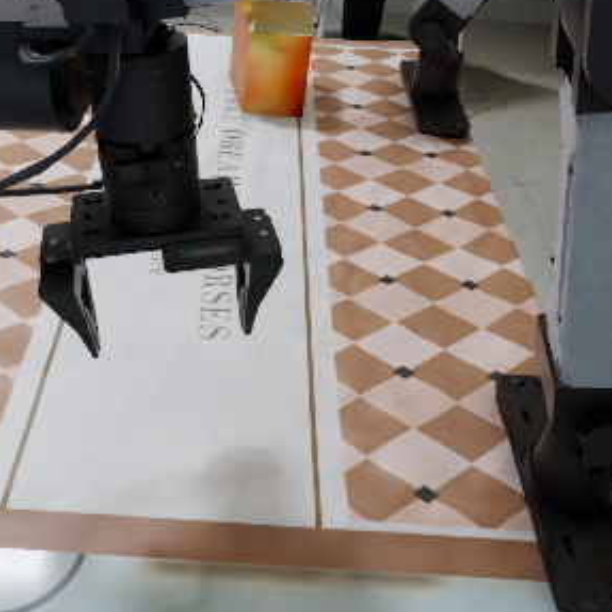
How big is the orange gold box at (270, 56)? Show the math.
Real span ≈ 15.9 cm
Edges: (265, 114), (276, 0)
Span in the image = sqrt((276 - 265)^2 + (114 - 0)^2) = 115 px
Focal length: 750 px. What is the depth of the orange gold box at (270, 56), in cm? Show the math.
Depth = focal length * real span / span in the image = 750 * 15.9 / 115 = 103.7 cm
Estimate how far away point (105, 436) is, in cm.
59.2
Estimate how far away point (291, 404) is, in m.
0.630
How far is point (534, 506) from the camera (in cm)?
54.7
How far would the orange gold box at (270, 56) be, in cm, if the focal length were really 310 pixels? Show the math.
Depth = focal length * real span / span in the image = 310 * 15.9 / 115 = 42.9 cm
